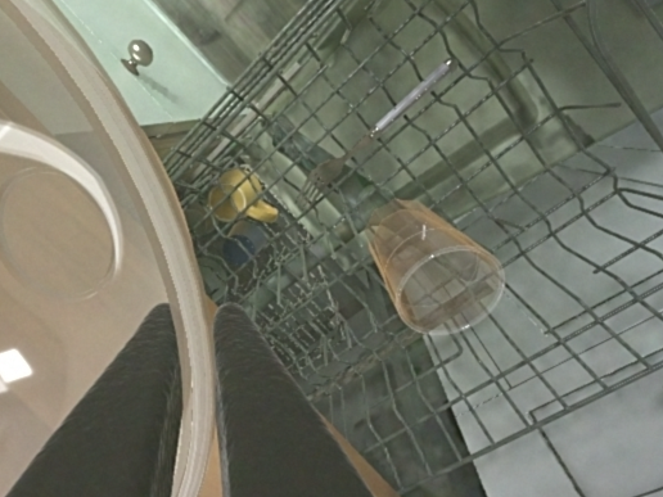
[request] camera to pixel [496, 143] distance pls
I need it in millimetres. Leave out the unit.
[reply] 693
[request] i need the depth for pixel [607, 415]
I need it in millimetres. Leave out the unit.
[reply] 435
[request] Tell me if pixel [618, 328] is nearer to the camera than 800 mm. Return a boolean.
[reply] true
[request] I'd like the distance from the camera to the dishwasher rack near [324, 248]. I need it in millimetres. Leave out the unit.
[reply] 496
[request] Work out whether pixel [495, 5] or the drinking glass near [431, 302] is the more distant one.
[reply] pixel [495, 5]
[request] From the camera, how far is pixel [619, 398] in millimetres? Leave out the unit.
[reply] 443
